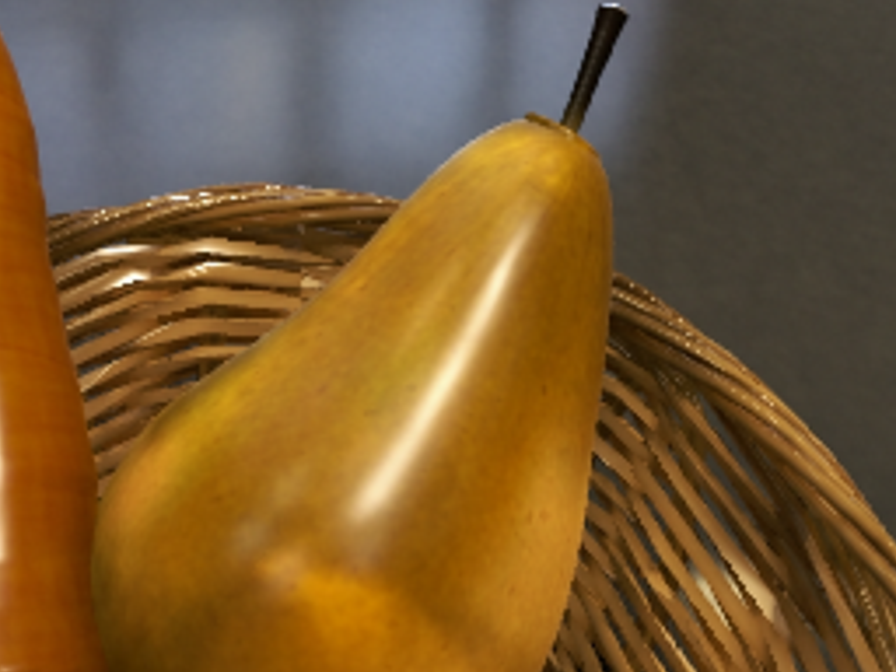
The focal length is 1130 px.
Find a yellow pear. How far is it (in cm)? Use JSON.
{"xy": [351, 526], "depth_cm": 13.1}
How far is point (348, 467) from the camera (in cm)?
13.4
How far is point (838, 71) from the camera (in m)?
0.351
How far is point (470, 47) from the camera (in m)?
0.346
